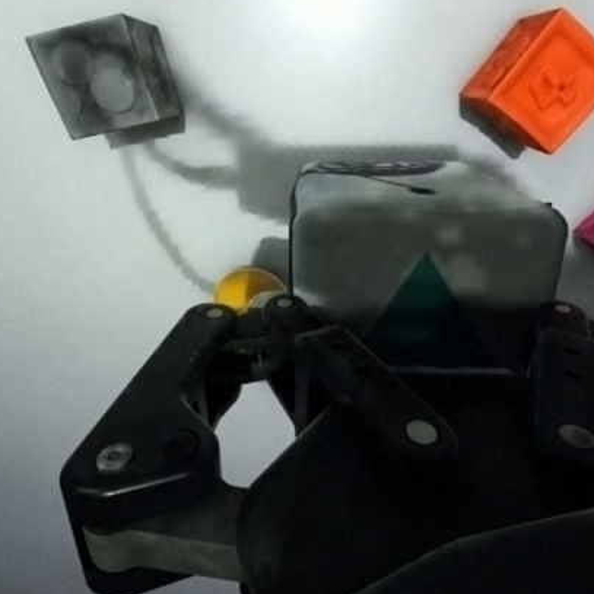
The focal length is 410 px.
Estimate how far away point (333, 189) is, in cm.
12.5
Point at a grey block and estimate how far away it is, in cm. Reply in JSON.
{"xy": [105, 82], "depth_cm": 22.6}
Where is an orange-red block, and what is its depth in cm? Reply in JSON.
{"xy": [568, 79], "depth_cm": 22.8}
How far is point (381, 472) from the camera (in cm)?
6.8
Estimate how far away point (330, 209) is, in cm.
11.1
